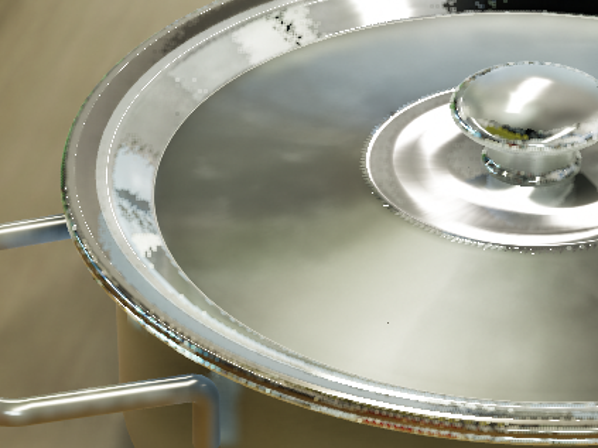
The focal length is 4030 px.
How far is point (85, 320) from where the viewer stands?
45.7 cm

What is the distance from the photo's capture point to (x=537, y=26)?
45.7cm

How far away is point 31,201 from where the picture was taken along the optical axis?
0.479 metres

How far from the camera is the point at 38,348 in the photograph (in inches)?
17.79

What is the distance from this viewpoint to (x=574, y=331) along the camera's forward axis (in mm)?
401

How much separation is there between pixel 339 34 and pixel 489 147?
45 mm

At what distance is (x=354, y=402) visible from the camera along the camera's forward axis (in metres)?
0.387

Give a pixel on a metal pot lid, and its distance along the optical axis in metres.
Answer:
[554,259], 0.409 metres

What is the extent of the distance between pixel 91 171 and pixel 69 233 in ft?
0.035

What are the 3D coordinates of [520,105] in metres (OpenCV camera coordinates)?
(0.023, -0.012, 0.417)

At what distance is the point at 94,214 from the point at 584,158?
5.2 cm

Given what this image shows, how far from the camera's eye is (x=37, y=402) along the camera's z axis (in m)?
0.397

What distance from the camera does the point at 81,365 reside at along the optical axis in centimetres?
44.9

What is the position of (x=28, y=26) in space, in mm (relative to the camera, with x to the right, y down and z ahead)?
(-35, -25, 516)
